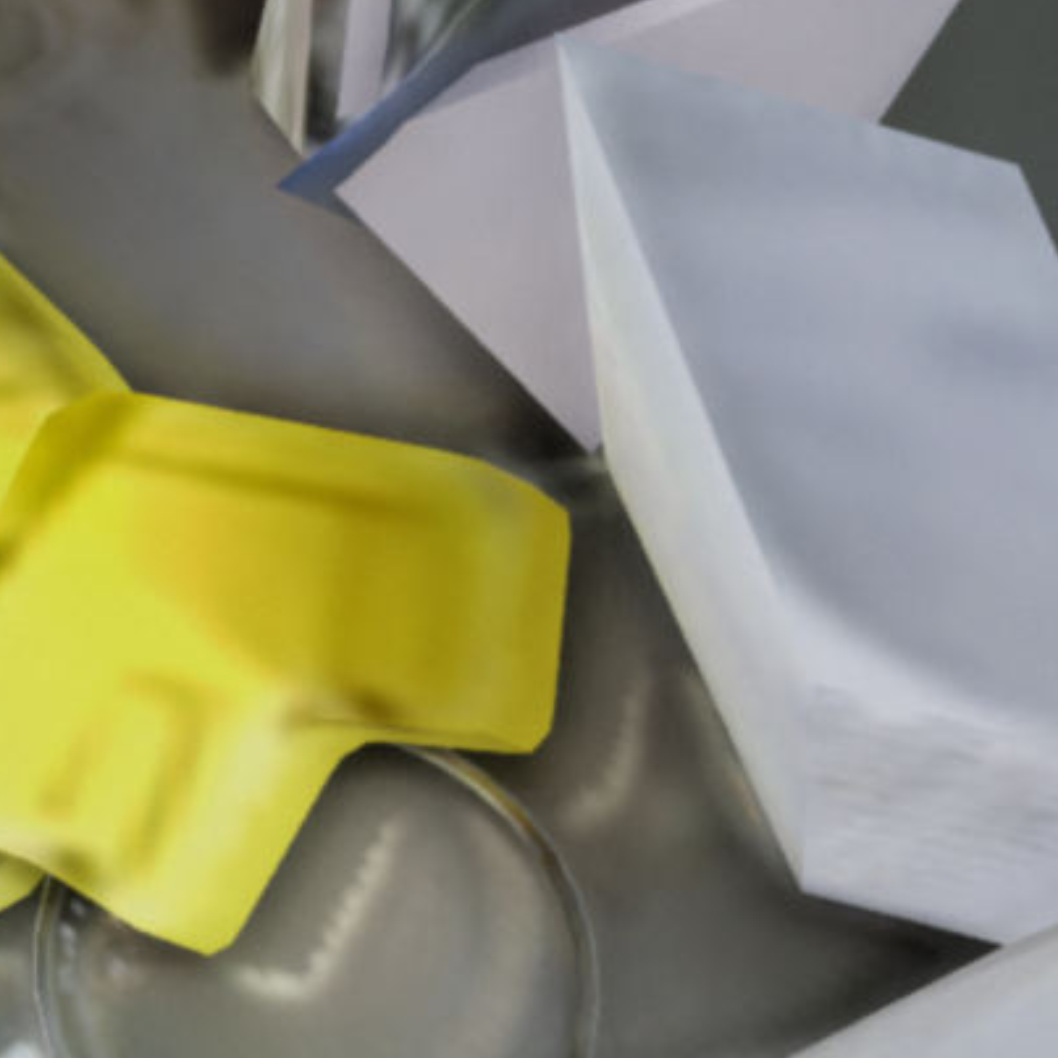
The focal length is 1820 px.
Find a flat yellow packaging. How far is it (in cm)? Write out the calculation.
Pixel: (258, 631)
Edges: (131, 926), (358, 435)
Apparent size = √((358 - 131)² + (926 - 435)²) = 541 px
True size ≈ 6.6 cm
Distance from the camera = focal length · true size / apparent size = 1820 · 6.6 / 541 = 22.2 cm
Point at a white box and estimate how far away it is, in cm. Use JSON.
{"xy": [920, 434], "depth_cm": 14.5}
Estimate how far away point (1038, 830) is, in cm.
16.7
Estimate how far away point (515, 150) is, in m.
0.189
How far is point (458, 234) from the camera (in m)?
0.195
